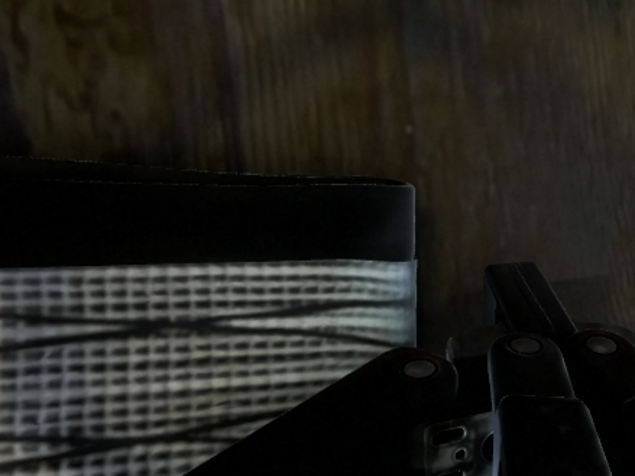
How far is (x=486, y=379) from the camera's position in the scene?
12.1cm

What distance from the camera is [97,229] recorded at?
131mm

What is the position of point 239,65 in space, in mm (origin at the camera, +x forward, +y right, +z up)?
(162, -16, 36)

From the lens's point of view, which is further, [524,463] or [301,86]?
[301,86]

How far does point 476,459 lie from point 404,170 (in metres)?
0.08

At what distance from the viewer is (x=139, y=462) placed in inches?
4.95

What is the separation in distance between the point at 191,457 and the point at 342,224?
0.162 feet

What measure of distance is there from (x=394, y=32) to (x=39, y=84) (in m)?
0.08

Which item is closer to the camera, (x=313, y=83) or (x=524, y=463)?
(x=524, y=463)

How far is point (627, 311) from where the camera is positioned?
0.20 metres

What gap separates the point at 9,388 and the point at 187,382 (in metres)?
0.03

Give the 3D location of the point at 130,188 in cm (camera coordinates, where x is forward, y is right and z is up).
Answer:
(13.5, -3.2, 0.8)

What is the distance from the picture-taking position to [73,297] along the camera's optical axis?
12.8 cm

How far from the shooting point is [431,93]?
0.18 meters

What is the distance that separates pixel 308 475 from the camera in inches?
3.72

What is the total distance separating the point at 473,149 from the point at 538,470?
0.363 ft

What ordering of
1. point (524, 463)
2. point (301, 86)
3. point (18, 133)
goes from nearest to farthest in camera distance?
point (524, 463) < point (18, 133) < point (301, 86)

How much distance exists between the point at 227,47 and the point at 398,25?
0.136 feet

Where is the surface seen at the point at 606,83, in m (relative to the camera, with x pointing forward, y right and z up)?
(0.198, 0.078, 0.042)

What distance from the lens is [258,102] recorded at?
16.3 cm

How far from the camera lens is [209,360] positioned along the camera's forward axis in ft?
0.43

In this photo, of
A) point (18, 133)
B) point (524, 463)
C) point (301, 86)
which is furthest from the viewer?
point (301, 86)
